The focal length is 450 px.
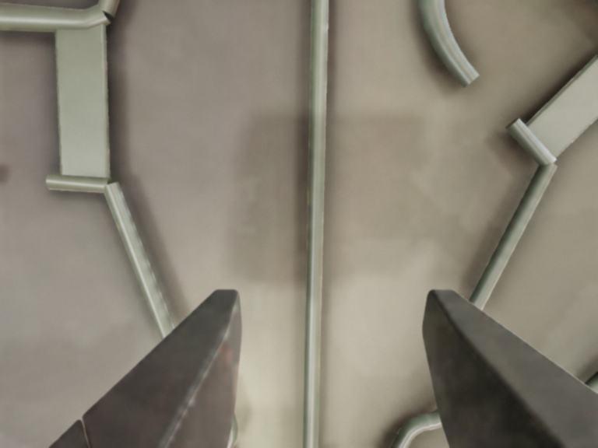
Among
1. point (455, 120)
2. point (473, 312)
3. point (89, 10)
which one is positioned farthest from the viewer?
point (455, 120)

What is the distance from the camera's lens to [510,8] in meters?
0.176

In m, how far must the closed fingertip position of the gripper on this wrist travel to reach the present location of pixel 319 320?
0.095

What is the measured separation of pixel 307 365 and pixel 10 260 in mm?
122

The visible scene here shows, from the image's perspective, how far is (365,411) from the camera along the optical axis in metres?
0.191

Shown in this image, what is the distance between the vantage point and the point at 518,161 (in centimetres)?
18.2

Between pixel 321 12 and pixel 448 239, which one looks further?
pixel 448 239

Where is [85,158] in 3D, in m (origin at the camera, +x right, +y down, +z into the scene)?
(-0.077, -0.024, 0.162)

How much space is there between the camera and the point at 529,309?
0.185 meters

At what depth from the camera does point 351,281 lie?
0.611ft

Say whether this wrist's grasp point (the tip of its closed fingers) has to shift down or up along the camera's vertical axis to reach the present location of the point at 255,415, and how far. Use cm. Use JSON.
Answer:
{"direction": "down", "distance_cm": 6.5}

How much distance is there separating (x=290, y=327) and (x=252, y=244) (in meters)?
0.038

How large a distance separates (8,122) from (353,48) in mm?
132

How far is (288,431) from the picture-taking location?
0.627 feet

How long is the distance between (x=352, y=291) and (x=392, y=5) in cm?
11.4

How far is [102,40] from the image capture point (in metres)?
0.158

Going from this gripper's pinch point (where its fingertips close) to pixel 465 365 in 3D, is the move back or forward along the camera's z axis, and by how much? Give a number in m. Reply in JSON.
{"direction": "back", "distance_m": 0.020}

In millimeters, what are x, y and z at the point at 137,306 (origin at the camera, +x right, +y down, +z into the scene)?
(-65, 33, 181)

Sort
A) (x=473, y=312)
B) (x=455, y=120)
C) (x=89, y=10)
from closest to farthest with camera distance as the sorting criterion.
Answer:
(x=473, y=312) < (x=89, y=10) < (x=455, y=120)

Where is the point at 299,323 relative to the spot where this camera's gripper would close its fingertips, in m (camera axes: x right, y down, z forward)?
(-0.006, 0.025, 0.104)

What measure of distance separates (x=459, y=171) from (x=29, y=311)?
0.179 m

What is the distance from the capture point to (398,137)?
7.13 inches

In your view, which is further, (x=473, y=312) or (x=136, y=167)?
(x=136, y=167)

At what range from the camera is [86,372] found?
0.601 ft

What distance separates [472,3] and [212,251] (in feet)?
0.463

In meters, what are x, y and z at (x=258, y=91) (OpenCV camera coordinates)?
(-0.016, -0.052, 0.176)

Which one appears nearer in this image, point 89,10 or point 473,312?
point 473,312
